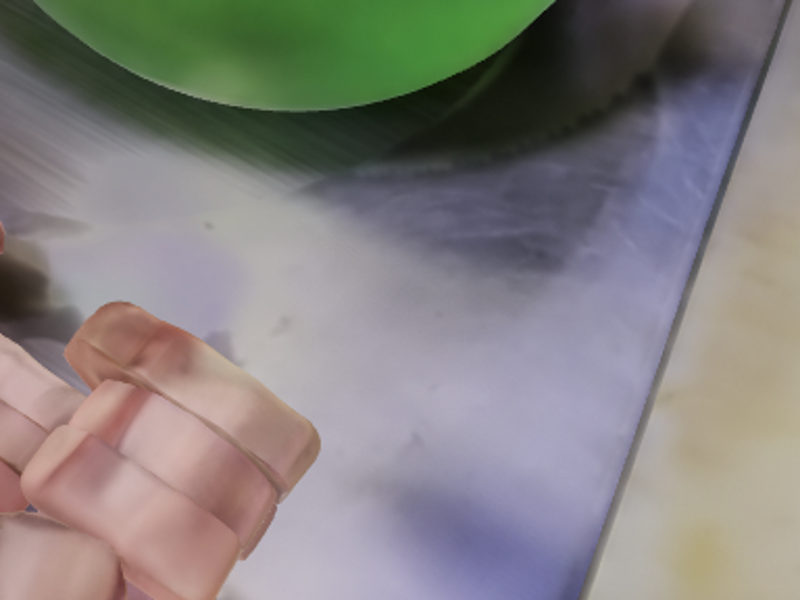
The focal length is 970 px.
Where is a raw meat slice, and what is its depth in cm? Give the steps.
Location: (194, 384)
Edge pixels: (81, 325), (311, 466)
Size in pixels = √((311 - 81)² + (466 - 325)²) = 270 px
Real size ≈ 6.8 cm
Distance from the camera = focal length × real size / size in pixels = 970 × 6.8 / 270 = 24.4 cm
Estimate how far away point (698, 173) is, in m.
0.376
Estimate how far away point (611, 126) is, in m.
0.384
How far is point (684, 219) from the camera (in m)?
0.364
